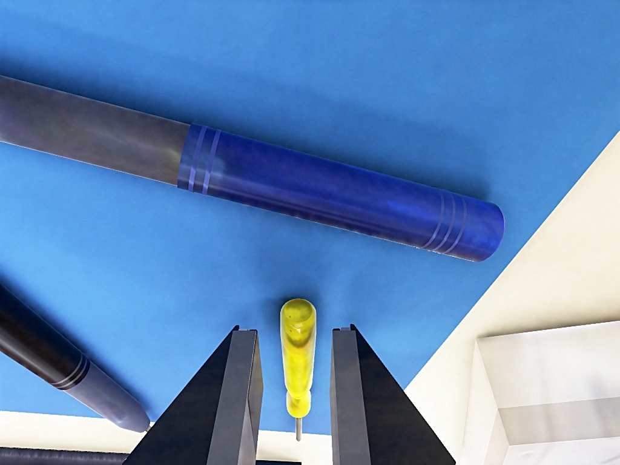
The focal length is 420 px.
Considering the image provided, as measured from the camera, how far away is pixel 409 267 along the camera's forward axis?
108 millimetres

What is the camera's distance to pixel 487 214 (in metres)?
0.083

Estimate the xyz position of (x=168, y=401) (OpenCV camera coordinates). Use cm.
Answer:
(-5.6, 6.7, 16.6)

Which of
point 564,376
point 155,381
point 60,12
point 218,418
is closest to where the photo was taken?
point 60,12

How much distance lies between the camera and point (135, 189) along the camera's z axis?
0.294 feet

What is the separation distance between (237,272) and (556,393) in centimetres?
9.6

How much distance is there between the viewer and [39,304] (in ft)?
0.391

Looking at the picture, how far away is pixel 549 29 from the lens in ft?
0.218

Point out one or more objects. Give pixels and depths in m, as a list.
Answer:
- blue precision screwdriver [459, 218]: 0.081 m
- black precision screwdriver [68, 375]: 0.129 m
- small yellow handled screwdriver [291, 318]: 0.111 m

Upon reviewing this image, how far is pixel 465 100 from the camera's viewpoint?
75mm

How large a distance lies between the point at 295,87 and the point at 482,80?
0.106 ft

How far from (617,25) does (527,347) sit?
0.313ft

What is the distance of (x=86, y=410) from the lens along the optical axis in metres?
0.172

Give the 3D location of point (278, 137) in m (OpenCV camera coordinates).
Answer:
(-0.006, -0.018, 0.080)

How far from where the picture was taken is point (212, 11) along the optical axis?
64 millimetres

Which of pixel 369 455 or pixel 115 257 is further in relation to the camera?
pixel 115 257

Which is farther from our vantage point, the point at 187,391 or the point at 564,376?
the point at 564,376

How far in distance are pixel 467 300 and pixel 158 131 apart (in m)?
0.092
